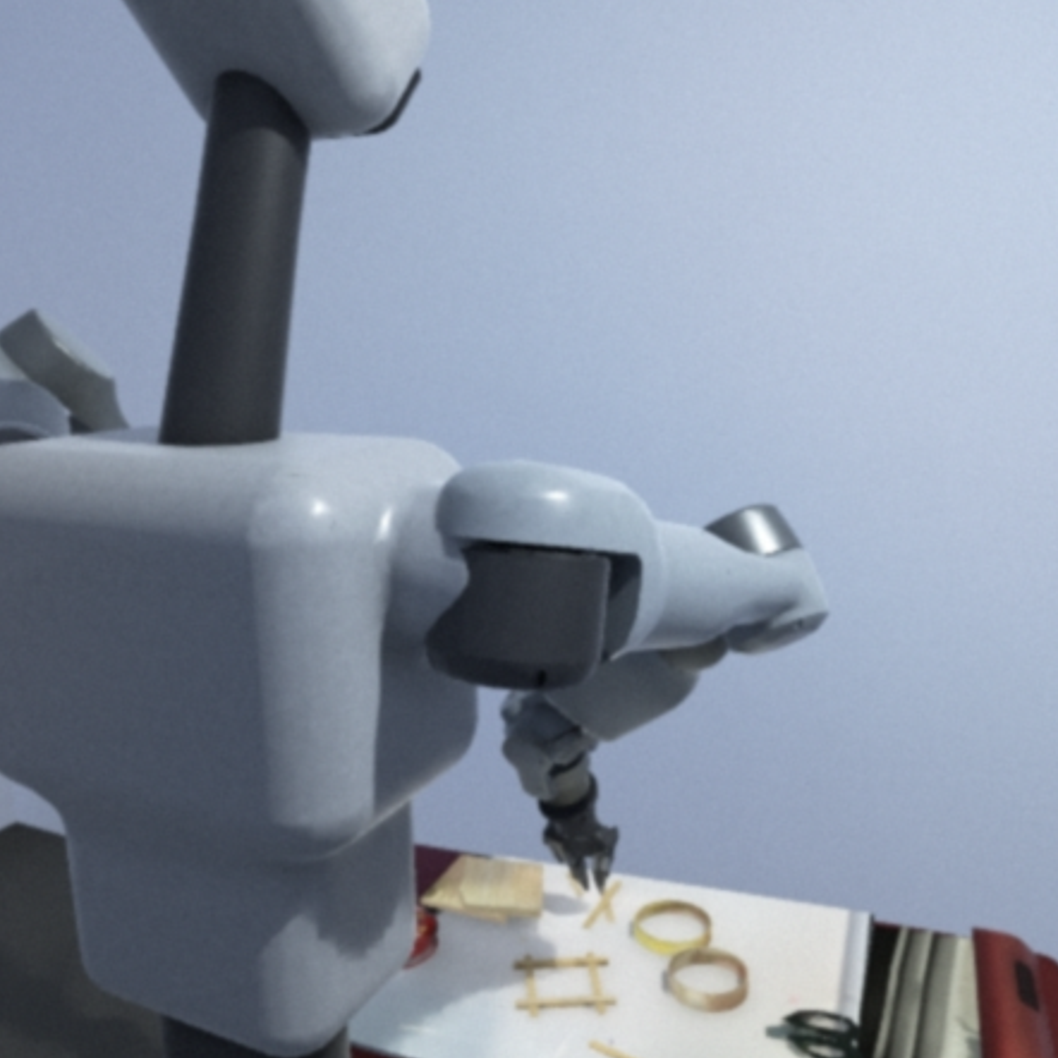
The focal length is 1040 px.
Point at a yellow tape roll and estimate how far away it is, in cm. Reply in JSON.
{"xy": [688, 910], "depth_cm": 132.0}
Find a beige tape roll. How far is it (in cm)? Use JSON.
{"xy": [738, 963], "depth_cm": 119.8}
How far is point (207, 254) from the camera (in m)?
0.614
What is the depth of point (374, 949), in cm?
68.4
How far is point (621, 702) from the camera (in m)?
1.000
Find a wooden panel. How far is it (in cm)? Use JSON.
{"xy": [518, 898], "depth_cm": 133.5}
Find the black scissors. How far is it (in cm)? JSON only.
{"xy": [781, 1030], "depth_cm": 110.6}
